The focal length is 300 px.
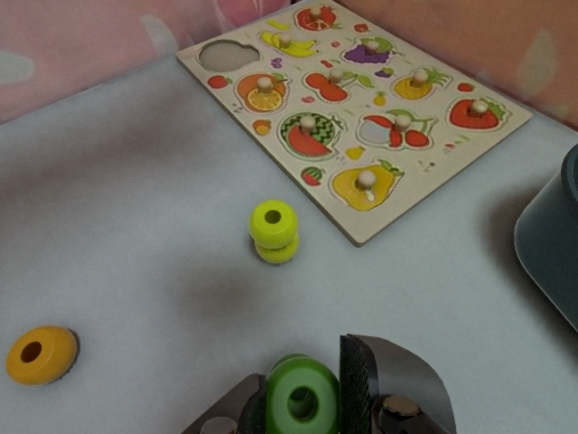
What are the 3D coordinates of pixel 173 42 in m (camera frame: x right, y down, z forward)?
(-0.135, -0.204, 0.348)

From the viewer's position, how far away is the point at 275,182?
0.248 m

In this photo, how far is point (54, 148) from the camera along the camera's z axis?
0.887 ft

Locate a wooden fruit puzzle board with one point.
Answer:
[247, 51]

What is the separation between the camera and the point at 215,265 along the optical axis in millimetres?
210

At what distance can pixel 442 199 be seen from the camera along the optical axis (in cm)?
23.8

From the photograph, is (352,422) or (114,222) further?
(114,222)

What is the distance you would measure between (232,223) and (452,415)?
0.180 m

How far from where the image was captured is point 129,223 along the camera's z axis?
0.748 ft

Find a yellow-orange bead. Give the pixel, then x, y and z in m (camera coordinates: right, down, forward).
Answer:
(55, 343), at (-0.130, 0.070, 0.166)

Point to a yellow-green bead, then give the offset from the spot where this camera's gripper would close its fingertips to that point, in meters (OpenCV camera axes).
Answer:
[265,217], offset (-0.020, -0.068, 0.072)

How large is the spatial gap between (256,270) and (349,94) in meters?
0.199

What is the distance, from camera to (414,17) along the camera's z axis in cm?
33.2

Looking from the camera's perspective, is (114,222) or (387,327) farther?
(114,222)

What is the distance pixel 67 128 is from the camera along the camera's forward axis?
284 mm

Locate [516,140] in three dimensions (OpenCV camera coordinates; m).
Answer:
(0.207, -0.070, 0.272)

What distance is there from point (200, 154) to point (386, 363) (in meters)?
0.233

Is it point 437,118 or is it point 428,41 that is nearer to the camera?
point 437,118

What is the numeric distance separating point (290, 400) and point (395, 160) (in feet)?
0.639

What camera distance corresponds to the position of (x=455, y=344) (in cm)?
18.2
